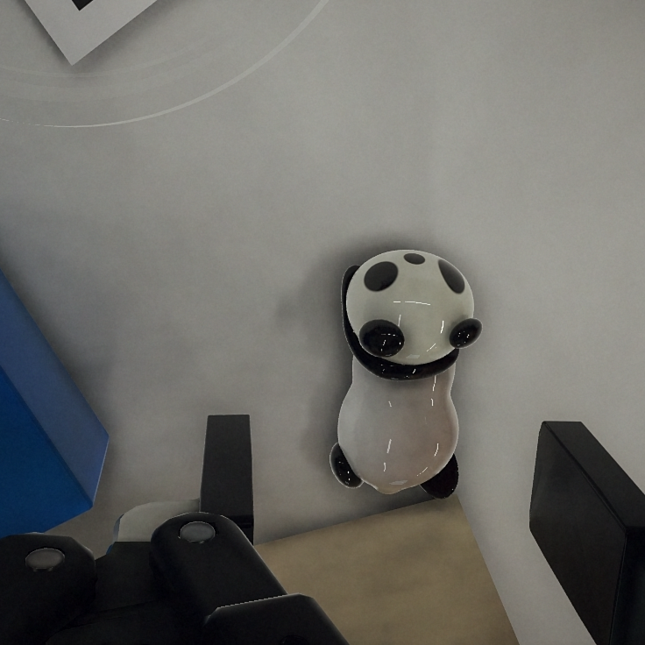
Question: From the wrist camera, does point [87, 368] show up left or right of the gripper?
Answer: Left

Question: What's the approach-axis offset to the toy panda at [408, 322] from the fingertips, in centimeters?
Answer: About 1.1cm

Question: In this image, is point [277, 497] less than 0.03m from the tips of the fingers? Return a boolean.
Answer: False

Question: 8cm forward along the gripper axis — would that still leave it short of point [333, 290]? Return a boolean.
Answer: False

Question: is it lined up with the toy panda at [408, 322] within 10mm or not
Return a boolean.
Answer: False

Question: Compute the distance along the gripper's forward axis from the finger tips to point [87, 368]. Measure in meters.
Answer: About 0.034m

